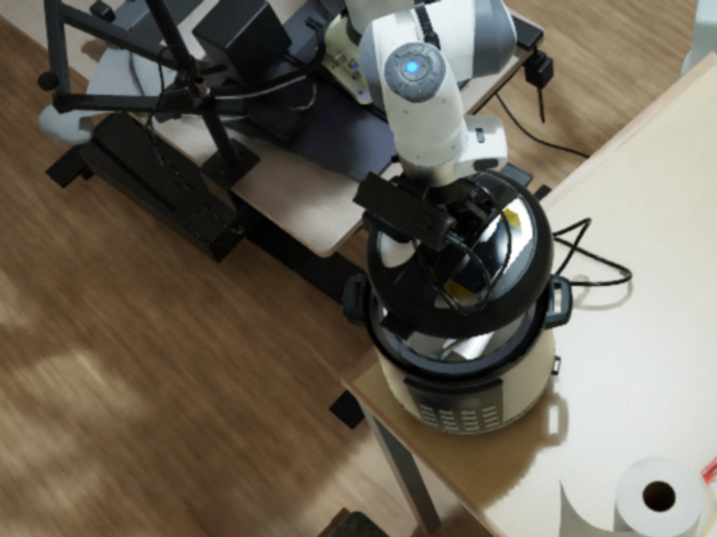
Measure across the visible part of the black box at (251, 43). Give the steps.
Physical size ≈ 14.3 cm
Edge pixels: (213, 7), (273, 64)
Size in the image = sqrt((273 - 213)^2 + (64 - 7)^2) = 83 px
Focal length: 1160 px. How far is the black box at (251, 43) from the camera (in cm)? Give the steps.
Depth = focal length * physical size / size in the image = 1160 * 14.3 / 83 = 199.9 cm
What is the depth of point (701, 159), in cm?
199.0
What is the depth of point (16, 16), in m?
2.30
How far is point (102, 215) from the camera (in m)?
3.03
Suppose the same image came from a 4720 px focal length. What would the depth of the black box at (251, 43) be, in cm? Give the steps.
Depth = focal length * physical size / size in the image = 4720 * 14.3 / 83 = 813.2 cm
